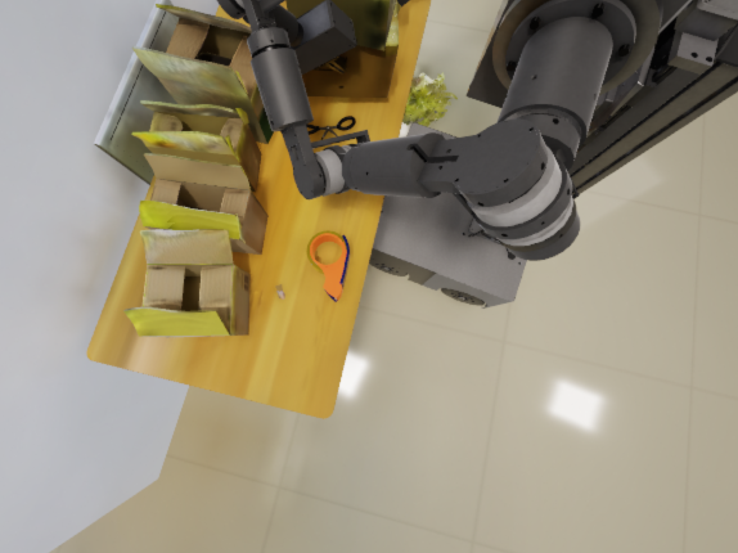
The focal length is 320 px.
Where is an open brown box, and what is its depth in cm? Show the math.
Pixel: (187, 265)
Endpoints: (185, 230), (188, 336)
Size in the image = √((188 − 185)² + (336 − 230)²) = 106 px
True size ≈ 21.6 cm
Distance from the camera = focal length × true size ÷ size in the image = 320 × 21.6 ÷ 106 = 65.2 cm
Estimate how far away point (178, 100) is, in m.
0.780
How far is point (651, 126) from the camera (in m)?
0.582
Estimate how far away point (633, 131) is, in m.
0.604
